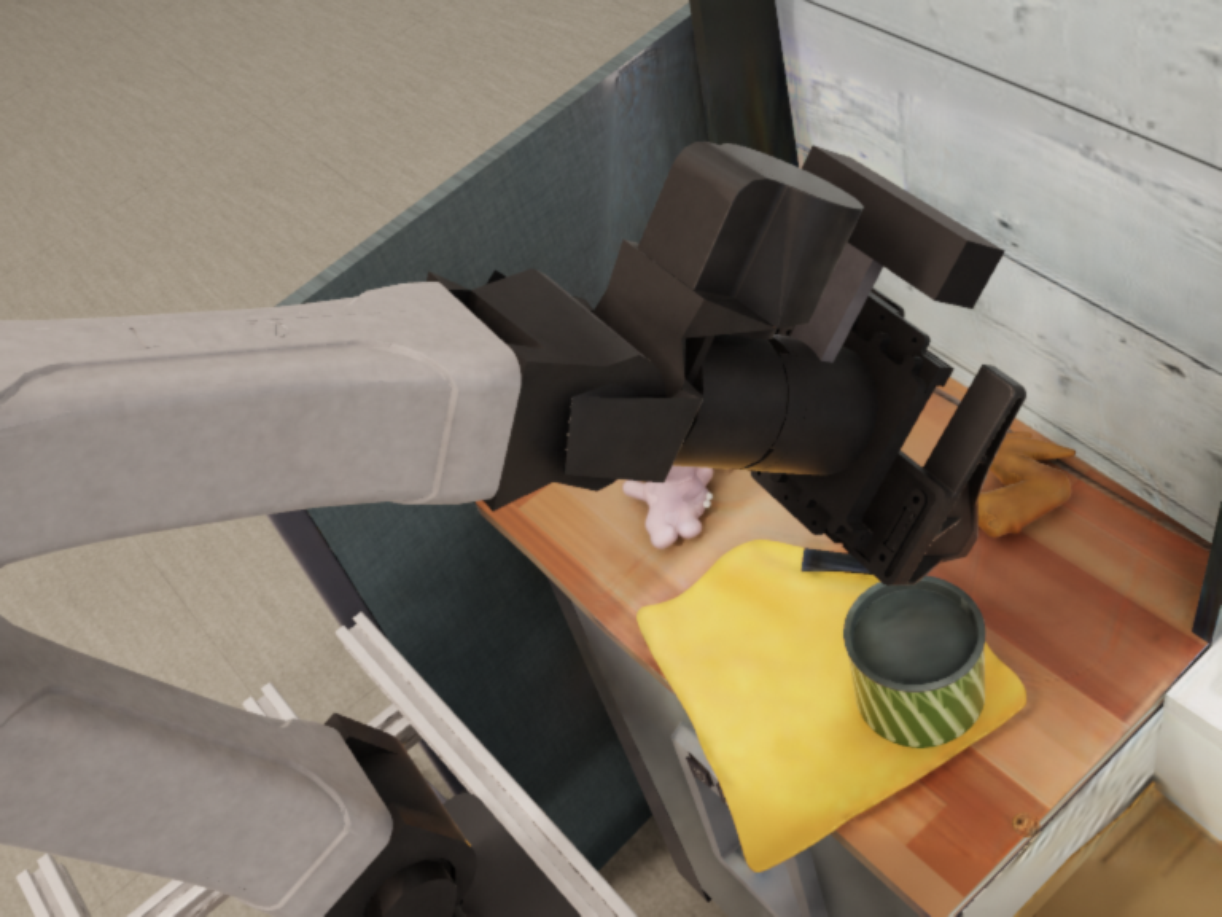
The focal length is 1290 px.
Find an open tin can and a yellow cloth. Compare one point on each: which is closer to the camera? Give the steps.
Open tin can: at (922, 666), depth ≈ 61.9 cm
Yellow cloth: at (734, 672), depth ≈ 69.8 cm
Comparison: 61.9 < 69.8
Closer to the camera: open tin can
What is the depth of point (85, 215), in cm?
223.6
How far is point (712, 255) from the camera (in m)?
0.447
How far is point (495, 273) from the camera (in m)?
0.460
